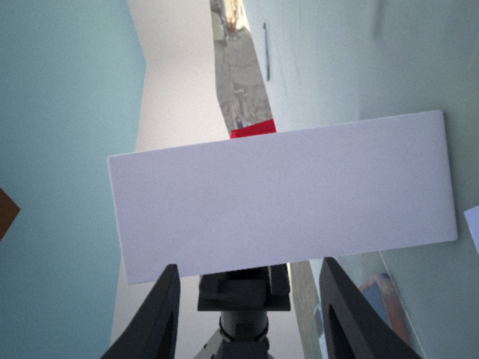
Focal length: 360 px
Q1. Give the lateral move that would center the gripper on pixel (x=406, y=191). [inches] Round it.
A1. 3 in right

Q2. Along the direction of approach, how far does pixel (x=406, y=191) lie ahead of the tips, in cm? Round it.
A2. Roughly 6 cm

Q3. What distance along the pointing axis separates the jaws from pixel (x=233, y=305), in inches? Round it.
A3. Roughly 5 in

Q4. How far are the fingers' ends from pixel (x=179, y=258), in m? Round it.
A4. Roughly 0.07 m

